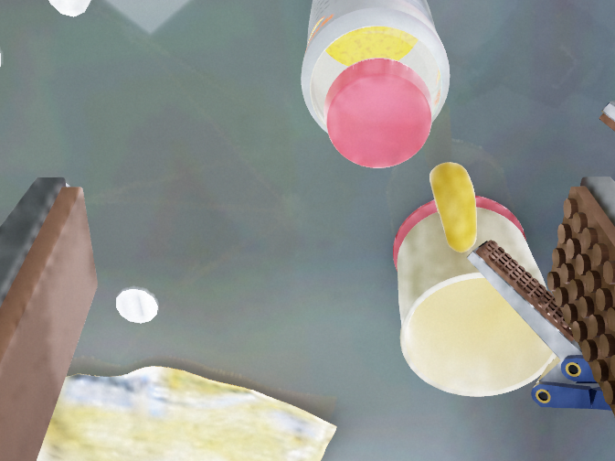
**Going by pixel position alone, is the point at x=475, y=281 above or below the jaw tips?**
below

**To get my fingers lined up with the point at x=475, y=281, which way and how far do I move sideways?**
4.9 inches to the right

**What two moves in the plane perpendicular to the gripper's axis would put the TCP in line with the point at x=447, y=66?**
2.3 inches to the right and 1.4 inches down

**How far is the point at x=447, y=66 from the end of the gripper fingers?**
6.5 inches

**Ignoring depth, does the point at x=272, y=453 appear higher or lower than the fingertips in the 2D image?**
lower

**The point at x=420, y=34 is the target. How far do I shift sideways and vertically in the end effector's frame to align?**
1.8 inches to the right and 0.9 inches down

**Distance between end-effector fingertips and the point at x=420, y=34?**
6.2 inches

